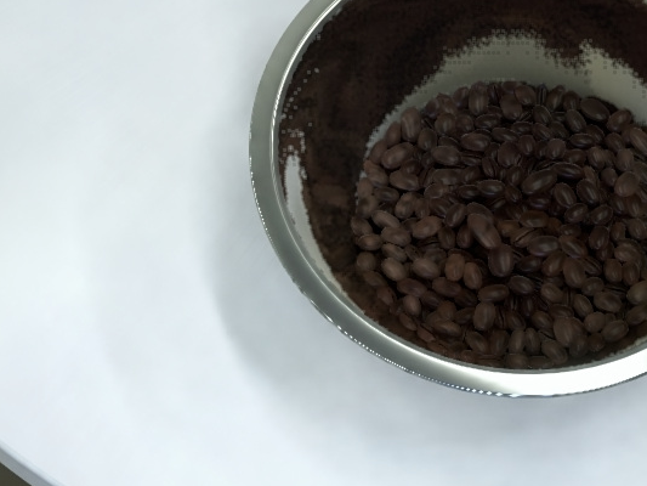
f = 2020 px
Operator: How much is the distance from the surface at x=448, y=407 to the silver bowl at x=397, y=58?
Robot: It's about 14.4 centimeters.
Operator: please estimate depth for the surface at x=484, y=247
Robot: 79.3 centimeters or so.
Operator: What is the distance between the surface at x=484, y=247 and the surface at x=279, y=394, measured point to point?
Robot: Around 9.9 centimeters, point to point.
